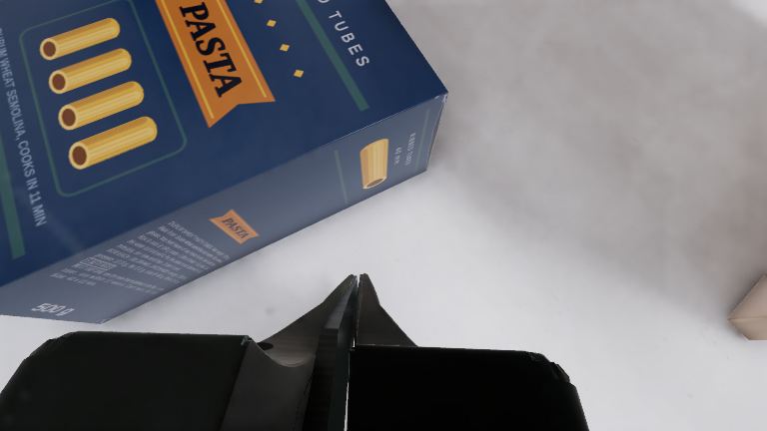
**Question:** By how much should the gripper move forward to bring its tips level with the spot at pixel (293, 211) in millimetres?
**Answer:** 43

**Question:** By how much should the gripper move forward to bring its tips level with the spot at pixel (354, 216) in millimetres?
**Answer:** 63

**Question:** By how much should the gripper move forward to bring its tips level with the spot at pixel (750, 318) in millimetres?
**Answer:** 11

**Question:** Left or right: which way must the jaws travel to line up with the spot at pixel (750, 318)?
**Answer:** right

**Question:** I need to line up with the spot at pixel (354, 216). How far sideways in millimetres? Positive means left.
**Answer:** 9

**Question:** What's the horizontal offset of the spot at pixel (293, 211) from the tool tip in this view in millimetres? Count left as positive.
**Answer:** 36

